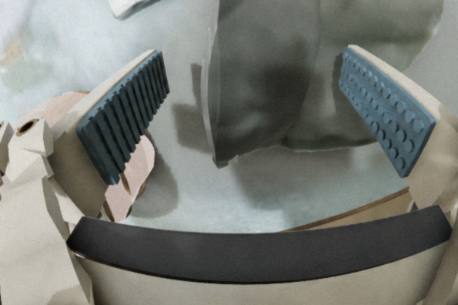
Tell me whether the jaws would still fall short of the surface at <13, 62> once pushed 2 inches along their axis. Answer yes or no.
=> No.
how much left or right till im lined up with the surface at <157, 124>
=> Left by 2.6 inches.
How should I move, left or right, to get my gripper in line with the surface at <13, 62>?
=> Left.
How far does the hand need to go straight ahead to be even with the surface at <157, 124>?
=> 1.0 inches.
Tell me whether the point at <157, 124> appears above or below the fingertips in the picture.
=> Below.
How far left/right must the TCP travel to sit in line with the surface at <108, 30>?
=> Left by 3.7 inches.
